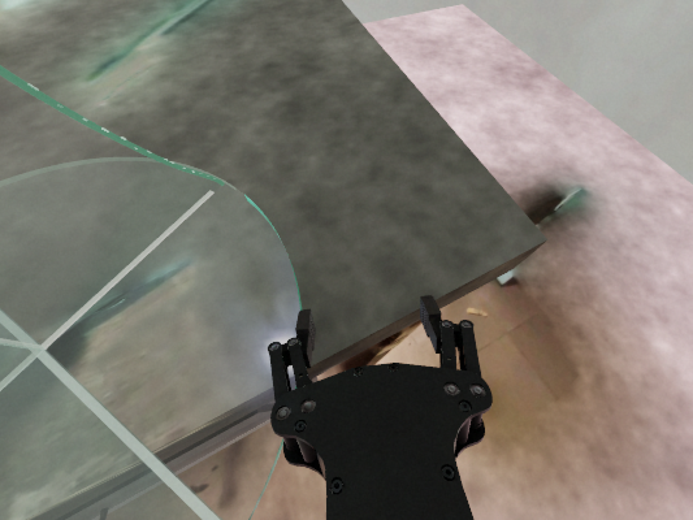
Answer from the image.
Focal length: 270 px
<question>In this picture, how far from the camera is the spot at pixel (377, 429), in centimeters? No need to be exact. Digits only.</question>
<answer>10</answer>
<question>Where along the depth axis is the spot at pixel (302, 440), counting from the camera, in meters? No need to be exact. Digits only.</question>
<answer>0.10</answer>
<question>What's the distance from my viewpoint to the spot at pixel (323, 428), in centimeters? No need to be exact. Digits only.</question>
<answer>10</answer>
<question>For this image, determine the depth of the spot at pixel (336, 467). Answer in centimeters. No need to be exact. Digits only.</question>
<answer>9</answer>
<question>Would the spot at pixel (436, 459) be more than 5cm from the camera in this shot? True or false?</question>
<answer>true</answer>
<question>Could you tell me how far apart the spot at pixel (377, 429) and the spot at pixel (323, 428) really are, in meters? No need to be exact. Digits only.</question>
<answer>0.02</answer>
